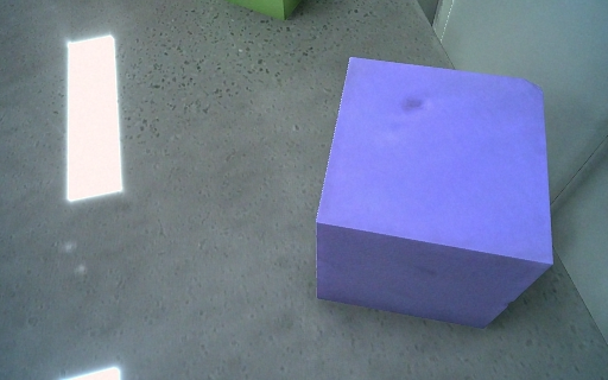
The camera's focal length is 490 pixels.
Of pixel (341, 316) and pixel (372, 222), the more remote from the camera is pixel (341, 316).
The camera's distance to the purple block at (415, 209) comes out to 12.7 centimeters.
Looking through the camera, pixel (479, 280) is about 13.6 centimeters away.
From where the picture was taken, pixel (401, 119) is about 14.2 centimeters away.
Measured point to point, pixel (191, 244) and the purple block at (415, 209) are 9.8 centimeters apart.
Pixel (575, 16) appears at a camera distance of 15.2 centimeters.
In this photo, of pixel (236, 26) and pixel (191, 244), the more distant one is pixel (236, 26).
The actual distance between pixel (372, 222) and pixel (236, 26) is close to 16.7 centimeters.
